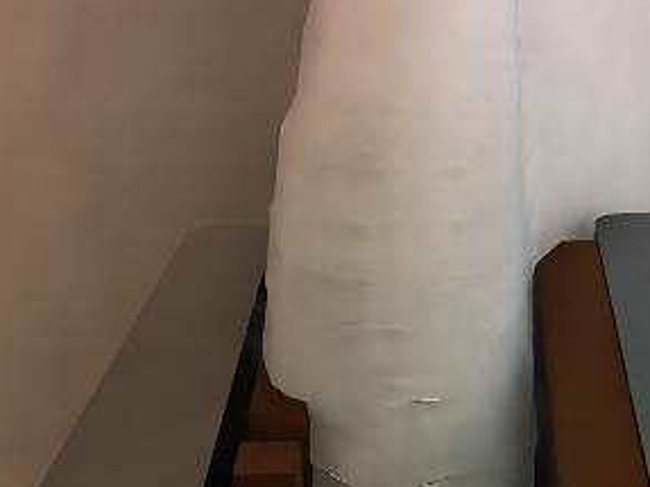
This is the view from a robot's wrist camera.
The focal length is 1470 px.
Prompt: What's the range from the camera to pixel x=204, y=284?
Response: around 6.3 centimeters

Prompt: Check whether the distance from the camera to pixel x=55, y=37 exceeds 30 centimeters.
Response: nope

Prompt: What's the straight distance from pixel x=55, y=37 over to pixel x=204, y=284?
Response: around 7.2 centimeters

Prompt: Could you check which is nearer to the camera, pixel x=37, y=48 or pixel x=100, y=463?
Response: pixel x=100, y=463

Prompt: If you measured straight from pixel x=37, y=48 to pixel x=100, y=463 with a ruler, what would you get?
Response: around 8.5 centimeters

